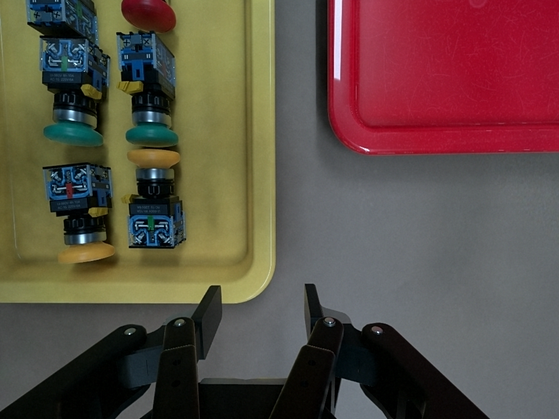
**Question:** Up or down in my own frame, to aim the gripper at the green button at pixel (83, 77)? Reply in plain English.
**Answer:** In the gripper's own frame, pointing straight at the green button at pixel (83, 77) requires the gripper to move up.

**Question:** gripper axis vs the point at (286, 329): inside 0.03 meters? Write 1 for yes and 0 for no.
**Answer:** 0

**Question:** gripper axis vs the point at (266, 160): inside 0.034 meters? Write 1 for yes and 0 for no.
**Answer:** 0

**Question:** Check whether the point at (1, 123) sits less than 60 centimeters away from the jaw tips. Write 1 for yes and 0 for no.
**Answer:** 1

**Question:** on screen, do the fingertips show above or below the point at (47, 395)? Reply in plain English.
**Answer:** The fingertips appear above the point at (47, 395) in the picture.

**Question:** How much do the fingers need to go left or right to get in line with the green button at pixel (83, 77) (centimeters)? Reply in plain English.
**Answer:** In the left-right direction, the green button at pixel (83, 77) is displaced from the claw by 14.0 centimeters to the left.

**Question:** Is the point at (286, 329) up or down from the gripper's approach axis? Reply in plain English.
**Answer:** In the gripper's own frame, the vertical direction toward the point at (286, 329) is down.

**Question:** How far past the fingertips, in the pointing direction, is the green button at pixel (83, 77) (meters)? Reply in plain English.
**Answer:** For the fingertips to be even with the green button at pixel (83, 77), the arm must advance 0.063 meters.

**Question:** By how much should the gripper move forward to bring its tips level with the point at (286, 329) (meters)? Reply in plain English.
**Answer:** Only counting the approach direction, the point at (286, 329) is forward of the fingertip plane by 0.075 meters.

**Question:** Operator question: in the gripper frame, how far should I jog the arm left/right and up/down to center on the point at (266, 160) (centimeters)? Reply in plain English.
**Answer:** To line the gripper up with the point at (266, 160) in its own frame, it should move 0.1 centimeters to the left and 8.3 centimeters up.

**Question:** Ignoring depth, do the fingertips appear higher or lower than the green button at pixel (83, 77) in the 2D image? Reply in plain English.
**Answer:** In the 2D image, the fingertips appear lower than the green button at pixel (83, 77).

